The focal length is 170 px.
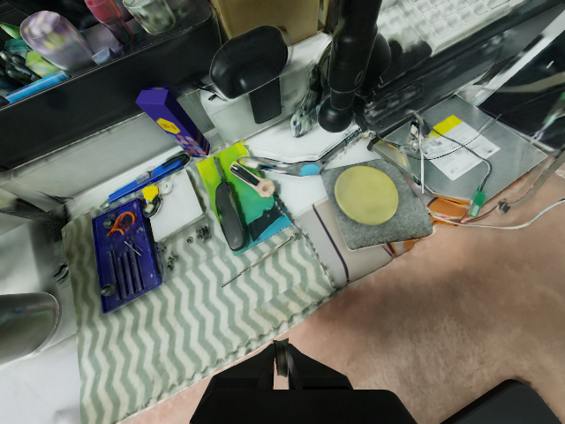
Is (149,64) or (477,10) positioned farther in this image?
(477,10)

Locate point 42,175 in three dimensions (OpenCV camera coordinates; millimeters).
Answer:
(-308, -47, 215)

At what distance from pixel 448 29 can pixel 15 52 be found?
19.34 inches

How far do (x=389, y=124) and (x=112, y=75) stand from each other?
0.303 metres

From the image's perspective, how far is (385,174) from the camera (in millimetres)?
198

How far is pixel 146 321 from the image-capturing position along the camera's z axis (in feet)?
0.617

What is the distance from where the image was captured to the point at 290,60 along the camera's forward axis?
0.214 m

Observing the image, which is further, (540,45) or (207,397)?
(540,45)

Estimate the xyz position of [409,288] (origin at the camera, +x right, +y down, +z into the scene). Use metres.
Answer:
(0.130, 0.078, 0.171)

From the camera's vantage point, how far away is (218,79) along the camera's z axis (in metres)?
0.157

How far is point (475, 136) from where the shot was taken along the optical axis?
20.3 cm

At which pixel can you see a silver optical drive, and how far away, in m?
[499, 140], 0.199 m

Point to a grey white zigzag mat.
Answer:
[155,352]

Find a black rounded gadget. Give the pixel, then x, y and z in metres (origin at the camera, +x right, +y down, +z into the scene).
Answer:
[236,70], at (-0.044, -0.133, 0.157)

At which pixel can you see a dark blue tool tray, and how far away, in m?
(131,285), 0.194 m

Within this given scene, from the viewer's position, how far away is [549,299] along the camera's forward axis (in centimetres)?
15.7

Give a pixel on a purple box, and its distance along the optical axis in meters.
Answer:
(167, 111), 0.182 meters

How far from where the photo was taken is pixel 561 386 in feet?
0.458

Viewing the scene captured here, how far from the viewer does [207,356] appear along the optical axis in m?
0.172

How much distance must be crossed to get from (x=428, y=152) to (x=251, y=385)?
27.3 cm

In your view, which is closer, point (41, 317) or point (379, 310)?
point (379, 310)

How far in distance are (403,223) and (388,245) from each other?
0.093 feet
